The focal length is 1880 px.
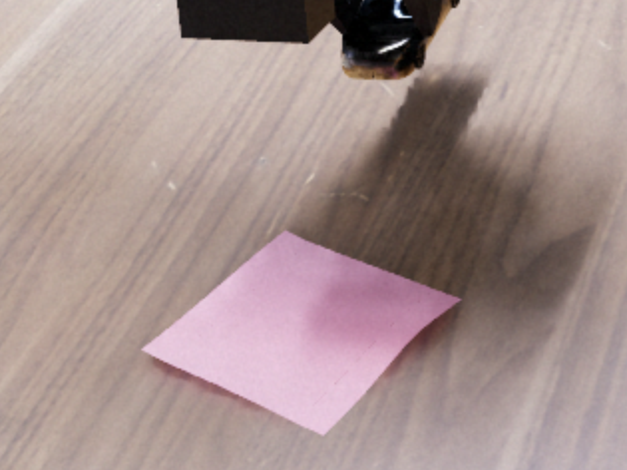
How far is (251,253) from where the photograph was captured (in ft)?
2.195

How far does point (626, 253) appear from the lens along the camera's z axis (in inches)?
25.01

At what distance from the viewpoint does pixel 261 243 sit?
67.3cm

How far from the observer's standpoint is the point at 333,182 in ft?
2.290

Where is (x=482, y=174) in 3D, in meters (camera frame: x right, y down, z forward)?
(0.062, -0.022, 0.687)

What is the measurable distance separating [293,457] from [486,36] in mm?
252

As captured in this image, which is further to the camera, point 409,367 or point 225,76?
point 225,76

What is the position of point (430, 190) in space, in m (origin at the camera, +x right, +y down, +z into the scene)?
(0.043, -0.016, 0.684)

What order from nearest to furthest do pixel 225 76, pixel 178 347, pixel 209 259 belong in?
pixel 178 347, pixel 209 259, pixel 225 76

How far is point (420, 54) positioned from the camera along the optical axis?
68.5 centimetres

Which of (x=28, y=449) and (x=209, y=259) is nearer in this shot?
(x=28, y=449)

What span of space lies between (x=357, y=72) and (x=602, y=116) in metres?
0.096

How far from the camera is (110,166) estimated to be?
0.731m

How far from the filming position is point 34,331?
25.66 inches

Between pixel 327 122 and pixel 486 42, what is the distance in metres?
0.080

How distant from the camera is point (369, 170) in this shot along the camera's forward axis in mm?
701

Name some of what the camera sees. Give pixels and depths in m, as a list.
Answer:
- pink sticky note (299, 351): 0.618 m

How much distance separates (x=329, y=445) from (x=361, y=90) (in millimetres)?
207
